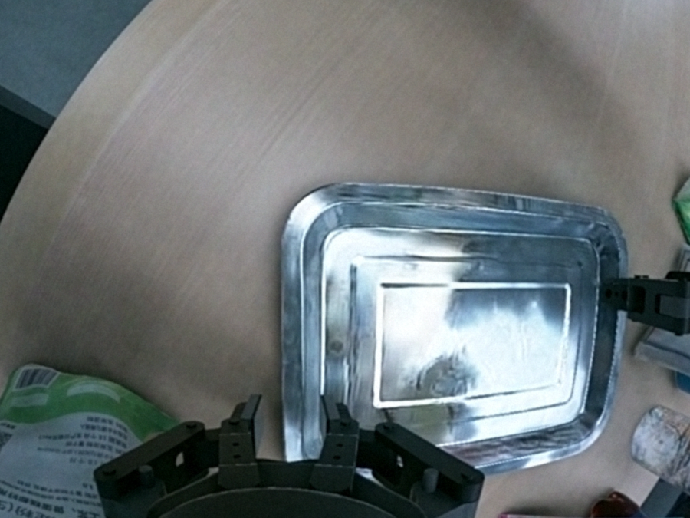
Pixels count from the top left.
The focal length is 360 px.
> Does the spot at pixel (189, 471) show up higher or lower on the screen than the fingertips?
Lower.
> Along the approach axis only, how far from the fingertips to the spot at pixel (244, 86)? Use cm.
Approx. 2.2 centimetres.
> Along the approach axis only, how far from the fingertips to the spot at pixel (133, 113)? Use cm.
Approx. 2.3 centimetres.
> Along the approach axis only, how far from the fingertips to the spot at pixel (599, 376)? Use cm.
Approx. 1.3 centimetres.
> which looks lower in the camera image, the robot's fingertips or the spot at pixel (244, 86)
The robot's fingertips.
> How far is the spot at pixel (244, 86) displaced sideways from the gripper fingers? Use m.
Left 0.030 metres.
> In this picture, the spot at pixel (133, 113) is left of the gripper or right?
Left.
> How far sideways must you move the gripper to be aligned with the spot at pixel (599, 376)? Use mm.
Right 236 millimetres.
